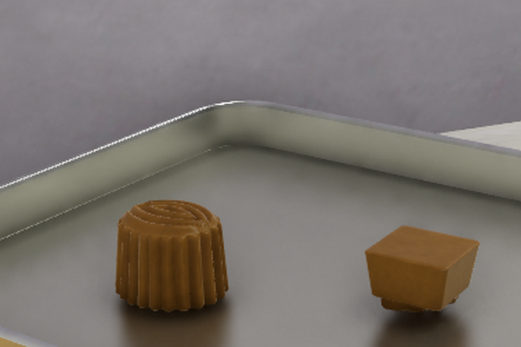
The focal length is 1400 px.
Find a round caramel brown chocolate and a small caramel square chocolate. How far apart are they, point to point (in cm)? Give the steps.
Round caramel brown chocolate: pixel (172, 257), depth: about 34.6 cm
Small caramel square chocolate: pixel (427, 282), depth: about 33.6 cm
Offset across the image: about 6.2 cm
Depth offset = 34.6 - 33.6 = 1.0 cm
Straight-line distance = sqrt(offset across the image^2 + depth offset^2) = sqrt(6.2^2 + 1.0^2) = 6.3 cm
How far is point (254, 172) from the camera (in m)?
0.453
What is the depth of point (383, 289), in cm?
34.4
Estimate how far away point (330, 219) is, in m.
0.412
